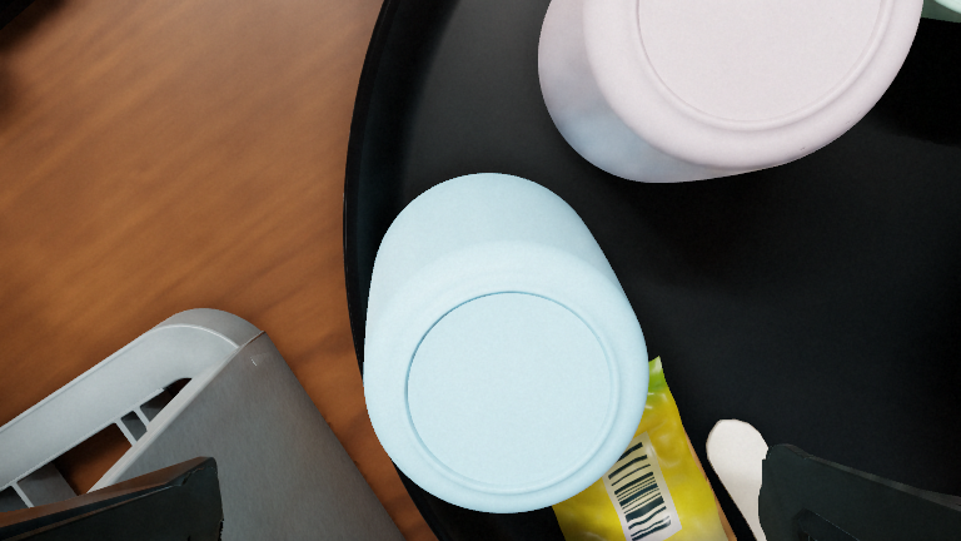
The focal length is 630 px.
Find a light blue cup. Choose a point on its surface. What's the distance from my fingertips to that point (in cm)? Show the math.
Where the fingertips would meet: at (495, 483), depth ≈ 10.2 cm
Light blue cup: at (533, 304), depth ≈ 11.8 cm
Forward = object depth - fingertip depth = 11.8 - 10.2 = 1.6 cm
Right of the fingertips ≈ 0.8 cm
Down from the fingertips ≈ -2.8 cm
Straight-line distance = √(forward² + right² + down²) = √(1.6² + 0.8² + (-2.8)²) = 3.3 cm
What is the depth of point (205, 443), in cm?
17.6
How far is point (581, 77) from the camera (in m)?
0.126
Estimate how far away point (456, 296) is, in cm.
11.7
